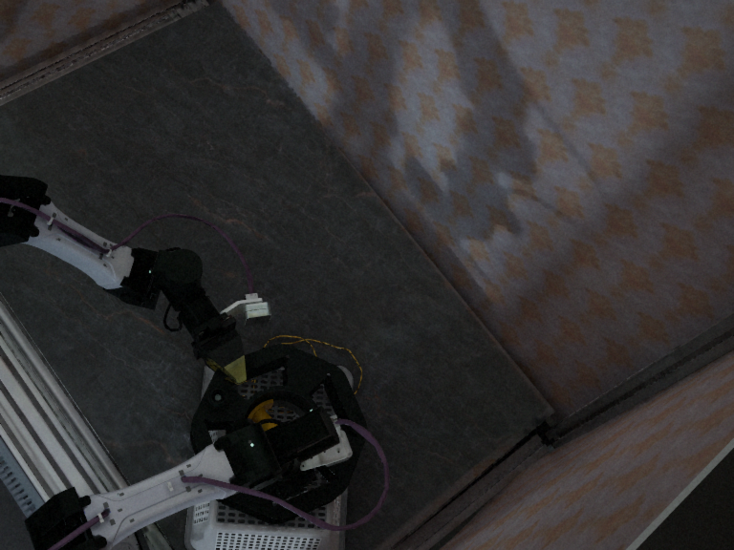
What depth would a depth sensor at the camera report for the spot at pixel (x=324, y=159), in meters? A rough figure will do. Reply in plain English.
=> About 1.8 metres.
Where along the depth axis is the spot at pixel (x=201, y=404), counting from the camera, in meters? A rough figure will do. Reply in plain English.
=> Roughly 1.3 metres from the viewpoint.
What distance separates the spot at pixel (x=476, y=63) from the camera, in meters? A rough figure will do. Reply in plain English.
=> 1.3 metres.
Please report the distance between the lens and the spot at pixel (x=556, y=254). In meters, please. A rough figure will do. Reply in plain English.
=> Close to 1.4 metres.
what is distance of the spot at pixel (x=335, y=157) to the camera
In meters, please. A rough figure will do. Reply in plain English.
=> Somewhere near 1.8 metres.
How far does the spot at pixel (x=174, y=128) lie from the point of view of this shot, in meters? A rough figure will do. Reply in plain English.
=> Roughly 1.8 metres.
